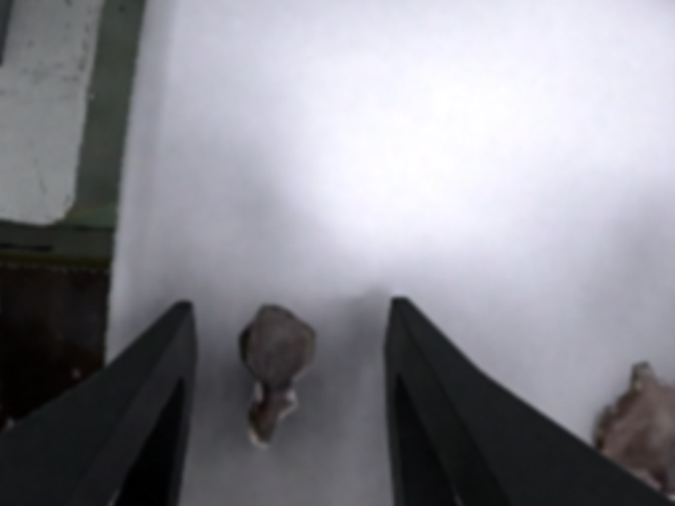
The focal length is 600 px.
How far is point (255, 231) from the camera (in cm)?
12.4
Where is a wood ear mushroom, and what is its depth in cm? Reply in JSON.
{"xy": [287, 354], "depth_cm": 11.7}
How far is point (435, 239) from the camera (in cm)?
12.3
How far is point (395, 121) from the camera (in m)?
0.123
